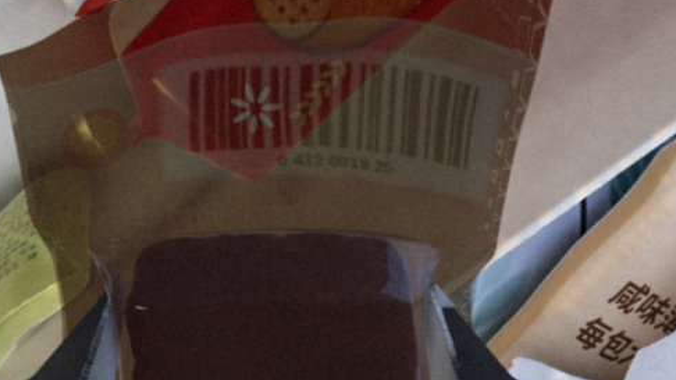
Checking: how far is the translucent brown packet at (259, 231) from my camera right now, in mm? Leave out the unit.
130
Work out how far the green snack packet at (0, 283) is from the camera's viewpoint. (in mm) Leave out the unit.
213
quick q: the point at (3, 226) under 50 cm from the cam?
Yes
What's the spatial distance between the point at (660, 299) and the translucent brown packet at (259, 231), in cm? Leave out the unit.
17.1
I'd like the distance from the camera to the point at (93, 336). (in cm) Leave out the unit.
12.3
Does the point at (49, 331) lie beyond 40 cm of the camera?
No
